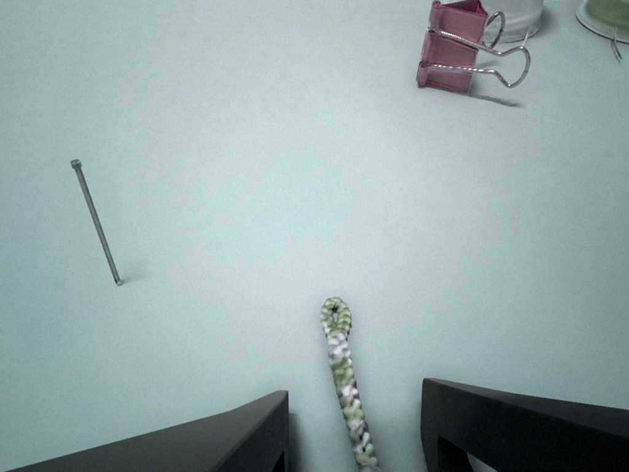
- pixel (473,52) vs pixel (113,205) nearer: pixel (113,205)
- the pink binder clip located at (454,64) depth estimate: 20.2 centimetres
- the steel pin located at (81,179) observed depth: 11.9 centimetres
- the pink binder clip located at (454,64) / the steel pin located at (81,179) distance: 14.9 centimetres
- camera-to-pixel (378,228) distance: 15.9 centimetres
